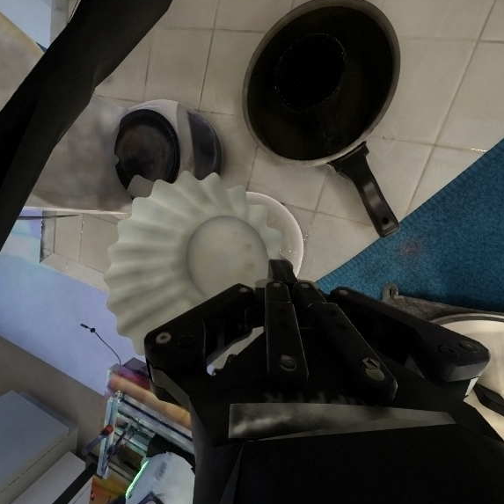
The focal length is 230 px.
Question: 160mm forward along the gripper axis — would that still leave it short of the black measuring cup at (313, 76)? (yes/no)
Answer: Yes.

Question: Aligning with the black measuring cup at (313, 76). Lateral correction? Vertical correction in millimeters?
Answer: 70mm to the right; 181mm up.

